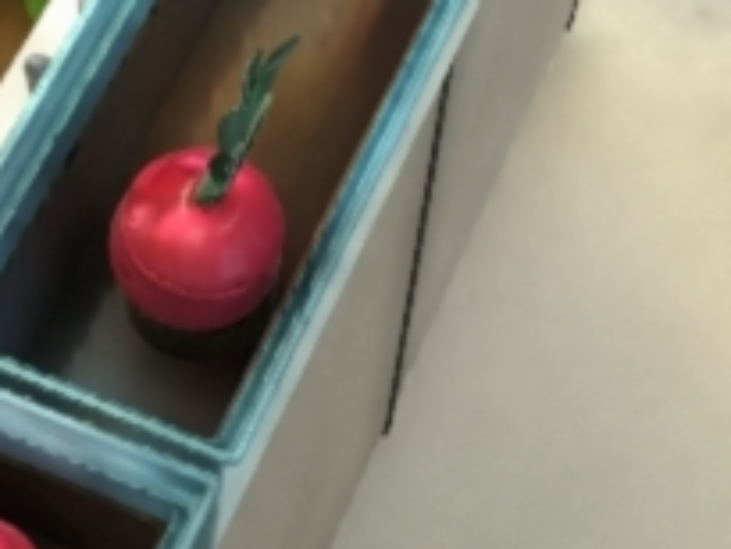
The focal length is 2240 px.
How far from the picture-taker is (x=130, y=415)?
595 mm

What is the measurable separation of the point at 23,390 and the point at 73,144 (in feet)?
0.26

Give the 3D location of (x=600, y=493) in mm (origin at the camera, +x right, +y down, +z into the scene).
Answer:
(146, 136, 1395)

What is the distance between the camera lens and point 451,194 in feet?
4.10

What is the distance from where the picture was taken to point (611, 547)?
137.9cm

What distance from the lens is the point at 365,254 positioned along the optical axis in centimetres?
101.2

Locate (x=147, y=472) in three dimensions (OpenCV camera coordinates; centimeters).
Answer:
(-5.7, 5.2, 59.3)

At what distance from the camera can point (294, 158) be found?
707 millimetres

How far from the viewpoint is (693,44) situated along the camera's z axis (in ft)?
5.12

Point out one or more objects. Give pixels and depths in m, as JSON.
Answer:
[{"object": "red toy radish", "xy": [190, 215], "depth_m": 0.624}]

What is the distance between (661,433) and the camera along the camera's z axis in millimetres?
1417

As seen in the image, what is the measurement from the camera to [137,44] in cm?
67.6
